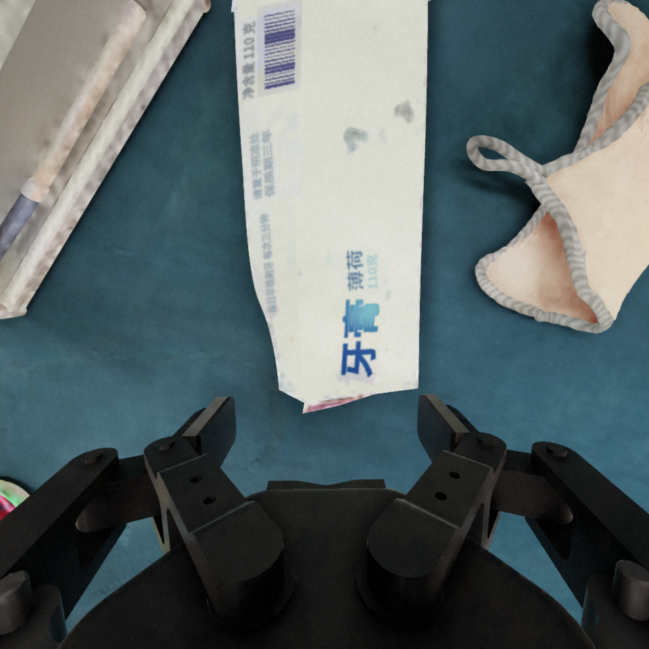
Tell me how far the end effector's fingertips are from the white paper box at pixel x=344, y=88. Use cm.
14.8 centimetres
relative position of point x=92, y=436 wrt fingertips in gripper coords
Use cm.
left: 15.6 centimetres, down: 4.2 centimetres, forward: 5.0 centimetres
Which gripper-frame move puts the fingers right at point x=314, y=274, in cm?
left: 0.6 centimetres, up: 6.4 centimetres, forward: 1.2 centimetres
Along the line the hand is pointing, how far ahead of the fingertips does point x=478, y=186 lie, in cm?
4.1 centimetres
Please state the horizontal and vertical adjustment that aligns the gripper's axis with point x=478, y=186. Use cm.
right: 8.5 centimetres, up: 11.3 centimetres
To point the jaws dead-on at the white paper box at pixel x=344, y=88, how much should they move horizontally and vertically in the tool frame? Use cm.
right: 0.8 centimetres, up: 14.8 centimetres
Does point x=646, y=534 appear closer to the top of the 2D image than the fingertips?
no
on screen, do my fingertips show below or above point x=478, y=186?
below
